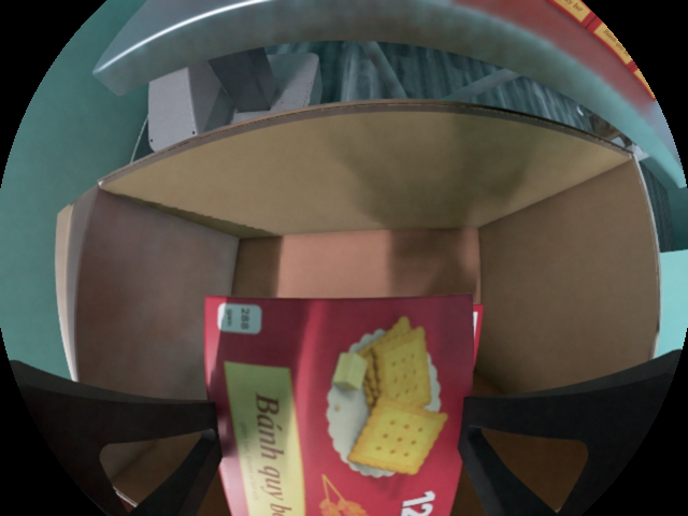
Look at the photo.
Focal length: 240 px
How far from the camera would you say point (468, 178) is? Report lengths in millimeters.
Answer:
about 175 millimeters
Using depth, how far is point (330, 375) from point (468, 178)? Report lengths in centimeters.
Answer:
about 18.3 centimeters
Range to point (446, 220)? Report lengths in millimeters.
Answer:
about 332 millimeters
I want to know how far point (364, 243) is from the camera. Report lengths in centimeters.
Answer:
about 38.5 centimeters
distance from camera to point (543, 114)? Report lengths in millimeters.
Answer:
about 939 millimeters
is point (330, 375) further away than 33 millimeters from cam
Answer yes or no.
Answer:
yes
